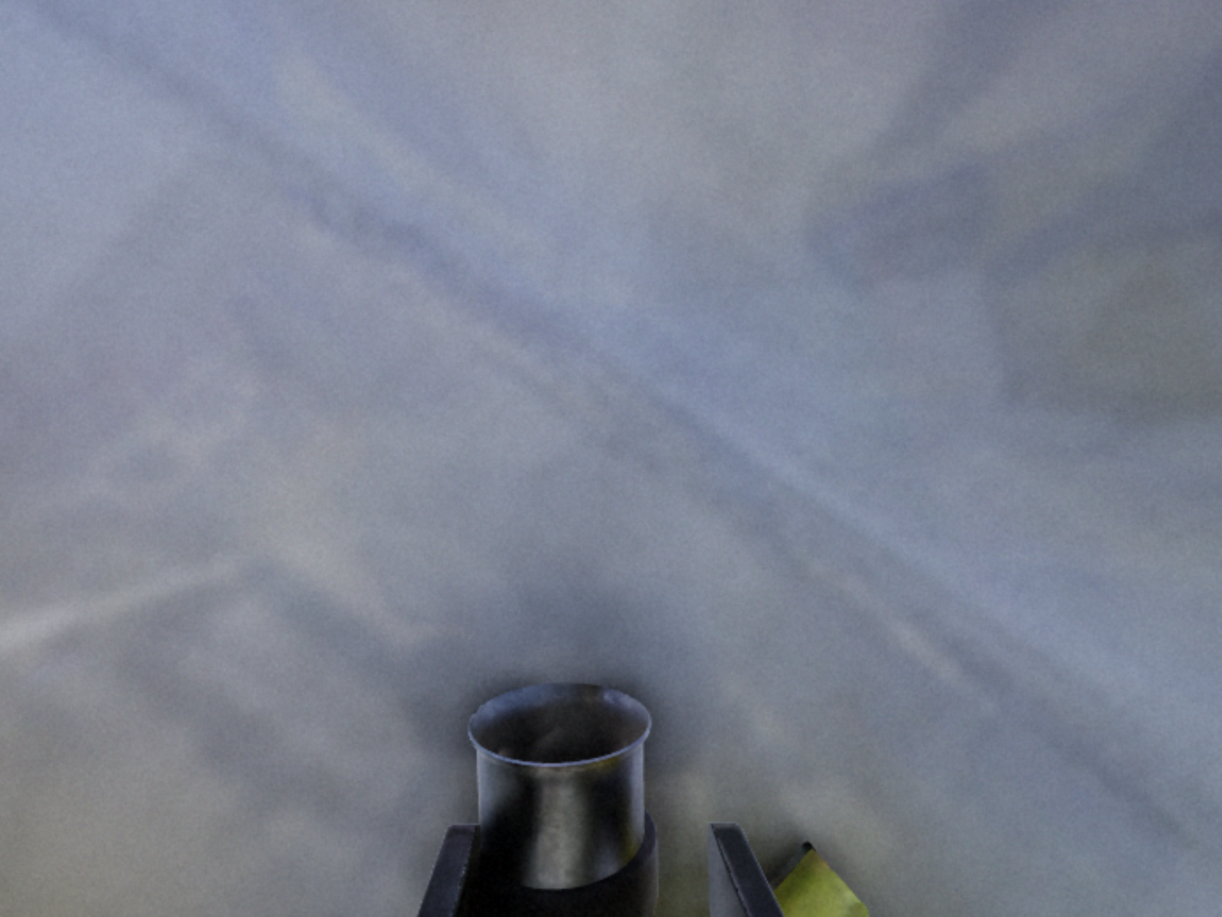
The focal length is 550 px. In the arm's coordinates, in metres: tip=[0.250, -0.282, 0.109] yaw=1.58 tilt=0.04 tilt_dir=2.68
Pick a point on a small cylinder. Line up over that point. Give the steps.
Small cylinder: at (543, 751)
Where the gripper would land: (587, 802)
Offset right in the picture ≈ -0.011 m
Offset up in the picture ≈ 0.013 m
Picture right, in the arm's axes = (cos(yaw), sin(yaw)) = (cos(1.58), sin(1.58)) = (-0.009, 1.000)
Picture up, in the arm's axes = (-sin(yaw), cos(yaw)) = (-1.000, -0.009)
Move = offset right × picture right + offset up × picture up = -0.011 × (-0.009, 1.000) + 0.013 × (-1.000, -0.009) = (-0.013, -0.011) m
Goal = tip + move = (0.250, -0.282) + (-0.013, -0.011) = (0.237, -0.293) m
Distance to move = √((-0.013)² + (-0.011)²) = 0.017 m
Already lined up (within 0.02 m)? 0.017 < 0.02, so yes
